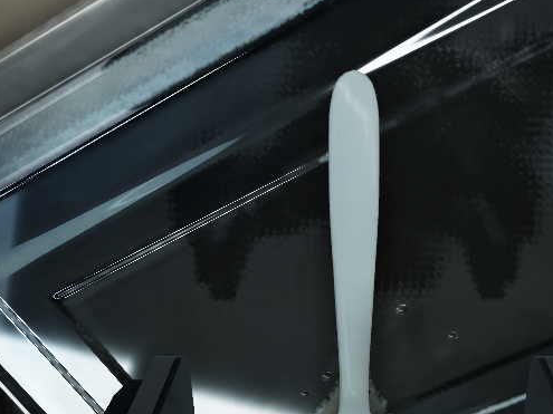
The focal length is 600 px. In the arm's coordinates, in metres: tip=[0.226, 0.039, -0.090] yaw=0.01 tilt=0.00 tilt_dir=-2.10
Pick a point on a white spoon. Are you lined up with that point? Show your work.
White spoon: pixel (361, 210)
Where the gripper would land: (359, 350)
Offset right in the picture ≈ 0.000 m
Offset up in the picture ≈ 0.038 m
Picture right, in the arm's axes = (cos(yaw), sin(yaw)) = (cos(0.01), sin(0.01)) = (1.000, 0.010)
Picture up, in the arm's axes = (-sin(yaw), cos(yaw)) = (-0.010, 1.000)
Move = offset right × picture right + offset up × picture up = 0.000 × (1.000, 0.010) + 0.038 × (-0.010, 1.000) = (0.000, 0.038) m
Target = tip + move = (0.226, 0.039) + (0.000, 0.038) = (0.226, 0.077) m
Distance to move = √(0.000² + 0.038²) = 0.038 m
Lined up (within 0.02 m)? 0.038 ≥ 0.02, so no
